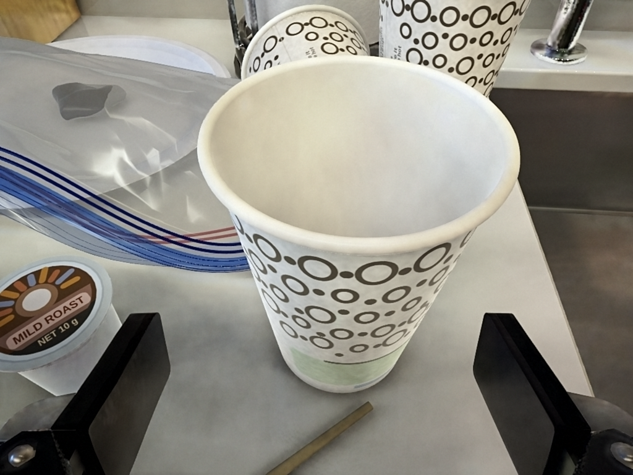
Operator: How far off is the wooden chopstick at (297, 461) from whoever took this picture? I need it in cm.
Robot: 16
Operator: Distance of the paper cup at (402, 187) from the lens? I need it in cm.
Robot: 17
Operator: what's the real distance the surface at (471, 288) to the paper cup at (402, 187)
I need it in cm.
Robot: 8
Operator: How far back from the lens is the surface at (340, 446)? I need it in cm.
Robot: 17
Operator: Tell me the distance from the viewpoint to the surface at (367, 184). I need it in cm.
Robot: 18
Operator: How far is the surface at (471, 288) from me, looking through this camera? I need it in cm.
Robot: 22
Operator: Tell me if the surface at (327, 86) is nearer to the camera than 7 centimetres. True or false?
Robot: false
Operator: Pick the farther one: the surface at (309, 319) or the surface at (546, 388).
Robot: surface at (309, 319)
